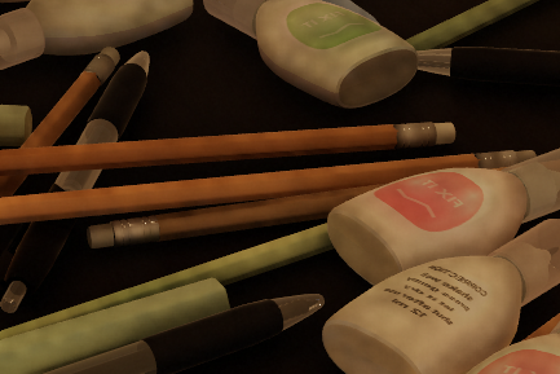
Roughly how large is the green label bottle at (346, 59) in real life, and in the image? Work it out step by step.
Physical span ≈ 5.6 cm
Opposite edges: (253, 13), (402, 87)
Apparent span = √((402 - 253)² + (87 - 13)²) = 166 px
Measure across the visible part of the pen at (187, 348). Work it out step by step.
Physical span ≈ 1.1 cm
Opposite edges: (180, 326), (194, 366)
Apparent span = √((194 - 180)² + (366 - 326)²) = 42 px
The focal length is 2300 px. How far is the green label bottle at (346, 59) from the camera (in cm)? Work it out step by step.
Distance = focal length · physical span / apparent span = 2300 · 5.6 / 166 = 77.6 cm
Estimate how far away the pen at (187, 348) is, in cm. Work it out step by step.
Distance = focal length · physical span / apparent span = 2300 · 1.1 / 42 = 60.2 cm
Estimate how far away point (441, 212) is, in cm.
62.0
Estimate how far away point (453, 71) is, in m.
0.725
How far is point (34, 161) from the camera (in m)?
0.645
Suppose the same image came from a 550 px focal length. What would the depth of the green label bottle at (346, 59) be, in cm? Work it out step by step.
Distance = focal length · physical span / apparent span = 550 · 5.6 / 166 = 18.6 cm
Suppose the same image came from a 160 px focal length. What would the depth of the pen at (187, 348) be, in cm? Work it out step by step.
Distance = focal length · physical span / apparent span = 160 · 1.1 / 42 = 4.2 cm
